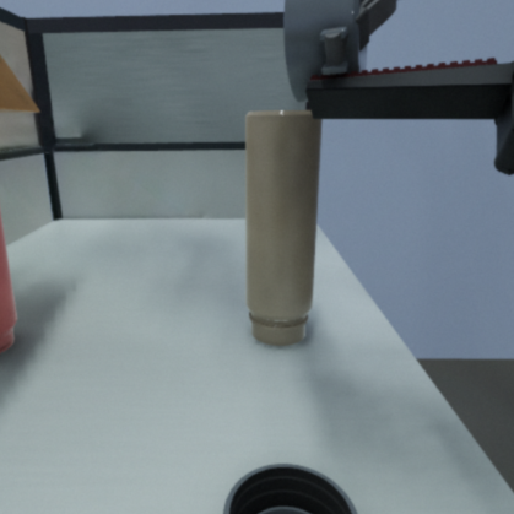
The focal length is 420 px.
The real-world width of the beige bottle near <275, 301> is close to 5.5 cm.
The z-distance from the camera to the beige bottle near <275, 301> is 33.4 cm.
The photo places the grey lid near <318, 1> at a depth of 17.2 cm.
The longest visible dimension of the beige bottle near <275, 301> is 18.3 cm.
